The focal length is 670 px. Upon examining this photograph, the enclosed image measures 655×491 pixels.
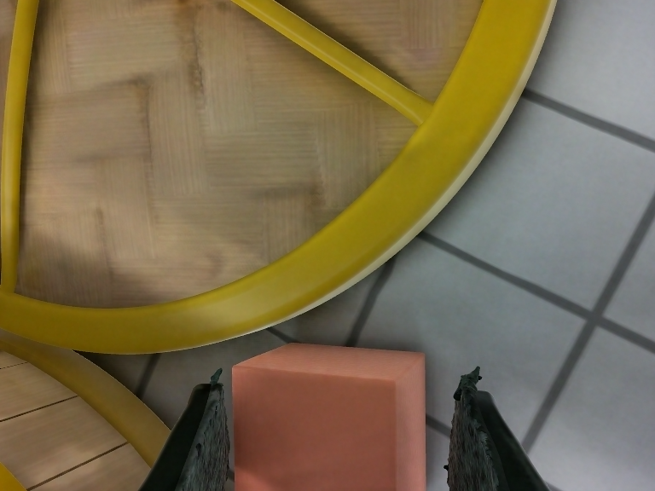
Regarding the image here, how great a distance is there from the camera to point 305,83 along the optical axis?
0.476 feet

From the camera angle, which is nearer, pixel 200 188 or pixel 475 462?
pixel 475 462

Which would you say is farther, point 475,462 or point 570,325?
point 570,325

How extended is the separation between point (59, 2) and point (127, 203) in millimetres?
48

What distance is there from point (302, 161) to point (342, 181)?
0.033ft

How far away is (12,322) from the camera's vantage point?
177 millimetres

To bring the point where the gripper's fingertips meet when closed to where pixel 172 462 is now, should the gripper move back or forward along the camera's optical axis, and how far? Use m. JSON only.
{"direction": "back", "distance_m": 0.024}

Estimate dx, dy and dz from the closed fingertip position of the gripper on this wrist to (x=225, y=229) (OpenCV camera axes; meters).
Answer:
(-0.026, -0.037, 0.021)

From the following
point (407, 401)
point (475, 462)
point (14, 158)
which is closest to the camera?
point (475, 462)

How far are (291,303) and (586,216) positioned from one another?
6.9 centimetres

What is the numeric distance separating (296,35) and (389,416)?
0.08 meters

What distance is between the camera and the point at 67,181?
0.16 meters

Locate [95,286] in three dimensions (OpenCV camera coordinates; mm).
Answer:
(-57, 10, 167)

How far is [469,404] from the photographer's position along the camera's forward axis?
0.12m

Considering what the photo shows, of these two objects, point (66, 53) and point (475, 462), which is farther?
point (66, 53)

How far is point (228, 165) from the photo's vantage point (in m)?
0.15

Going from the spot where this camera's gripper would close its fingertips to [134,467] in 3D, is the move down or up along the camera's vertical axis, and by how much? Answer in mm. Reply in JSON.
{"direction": "down", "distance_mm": 21}

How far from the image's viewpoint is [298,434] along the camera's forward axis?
136 mm

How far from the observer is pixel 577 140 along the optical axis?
151mm

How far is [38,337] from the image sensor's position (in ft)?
0.57

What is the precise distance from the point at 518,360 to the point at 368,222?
48 millimetres

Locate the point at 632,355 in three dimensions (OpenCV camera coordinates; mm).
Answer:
(67, 24, 148)

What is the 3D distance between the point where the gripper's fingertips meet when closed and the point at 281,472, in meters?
0.02

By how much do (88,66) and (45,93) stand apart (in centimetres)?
1.4

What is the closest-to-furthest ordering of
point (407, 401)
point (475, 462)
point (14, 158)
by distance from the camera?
1. point (475, 462)
2. point (407, 401)
3. point (14, 158)

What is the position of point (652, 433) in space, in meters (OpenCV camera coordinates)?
(0.071, 0.041, 0.147)

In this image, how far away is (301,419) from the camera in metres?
0.14
